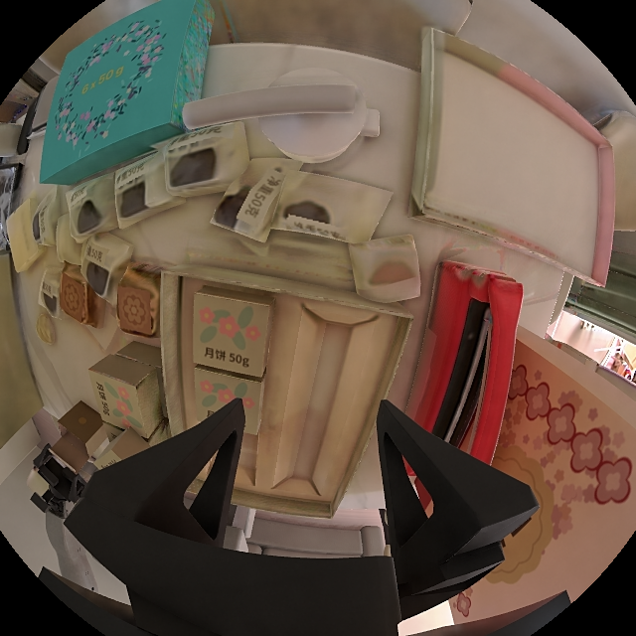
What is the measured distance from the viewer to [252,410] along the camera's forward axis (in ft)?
1.018

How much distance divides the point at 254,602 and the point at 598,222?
632mm

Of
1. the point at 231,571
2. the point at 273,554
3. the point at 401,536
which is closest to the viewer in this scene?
the point at 231,571

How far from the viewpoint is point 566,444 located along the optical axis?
0.440 ft

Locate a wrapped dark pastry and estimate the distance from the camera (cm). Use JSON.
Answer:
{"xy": [365, 207], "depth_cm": 27.9}

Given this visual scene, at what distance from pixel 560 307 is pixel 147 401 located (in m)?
1.113

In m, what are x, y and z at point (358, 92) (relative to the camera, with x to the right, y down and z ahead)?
(0.041, -0.232, 0.200)

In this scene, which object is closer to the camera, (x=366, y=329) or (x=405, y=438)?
(x=405, y=438)

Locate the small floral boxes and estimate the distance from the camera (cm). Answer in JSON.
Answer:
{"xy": [222, 313], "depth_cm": 27.2}

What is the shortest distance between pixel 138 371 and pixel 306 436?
262mm

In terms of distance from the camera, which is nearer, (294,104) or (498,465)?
(294,104)

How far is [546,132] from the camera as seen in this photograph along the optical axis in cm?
23.0

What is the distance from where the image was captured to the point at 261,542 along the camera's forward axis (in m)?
1.336

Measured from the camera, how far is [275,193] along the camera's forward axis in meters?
0.259

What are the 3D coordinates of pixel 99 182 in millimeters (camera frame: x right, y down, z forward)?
(-304, -189, 243)

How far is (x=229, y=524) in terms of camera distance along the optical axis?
47.9 centimetres

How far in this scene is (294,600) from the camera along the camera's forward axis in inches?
0.99

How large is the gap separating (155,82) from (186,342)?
329 mm

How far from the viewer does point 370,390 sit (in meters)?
0.329
